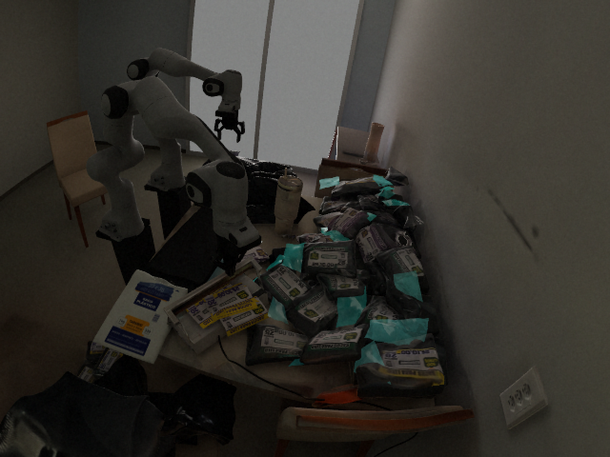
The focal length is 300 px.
(1) Next: the black pack at (402,349) or the spot at pixel (251,336), which is closer to the camera?
Solution: The black pack at (402,349)
(2) How far from the dark grey pack at (258,348) is the black pack at (402,349)?
Solution: 397mm
(3) Which is closest to the camera between the dark grey pack at (258,348) and the spot at pixel (51,416)?
Solution: The spot at pixel (51,416)
(4) Going by depth from the camera, is the spot at pixel (71,190) the nearer one relative to the spot at pixel (411,251)? Return a boolean.
Solution: False
(5) How far does the spot at pixel (208,276) lie from the point of view of this shot?
Solution: 1029mm
